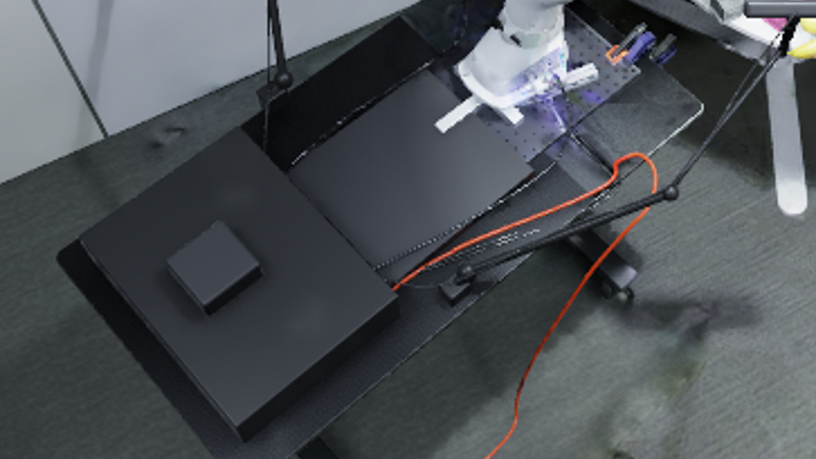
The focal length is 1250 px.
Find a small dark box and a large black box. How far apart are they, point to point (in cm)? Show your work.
Small dark box: pixel (232, 264), depth ~ 217.9 cm
Large black box: pixel (268, 345), depth ~ 215.6 cm
Offset across the image ~ 15.2 cm
Depth offset = 217.9 - 215.6 = 2.3 cm
Distance = sqrt(offset across the image**2 + depth offset**2) = sqrt(15.2**2 + 2.3**2) = 15.4 cm
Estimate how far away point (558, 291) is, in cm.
319.6
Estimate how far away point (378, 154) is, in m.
2.441
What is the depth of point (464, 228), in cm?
237.1
